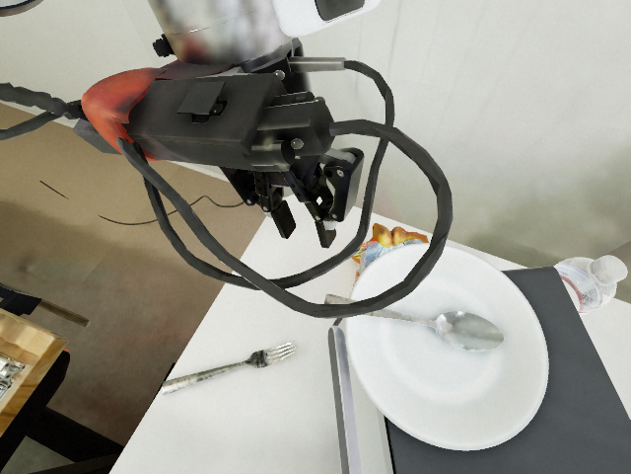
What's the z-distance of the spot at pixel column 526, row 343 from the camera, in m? The depth is 0.278 m.
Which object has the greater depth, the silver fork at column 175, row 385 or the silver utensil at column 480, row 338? The silver fork is more distant.
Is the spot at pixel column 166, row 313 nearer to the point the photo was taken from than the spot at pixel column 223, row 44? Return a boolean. False
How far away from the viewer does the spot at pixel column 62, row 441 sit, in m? Estimated at 0.991 m.
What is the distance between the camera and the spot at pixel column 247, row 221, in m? About 1.486 m.
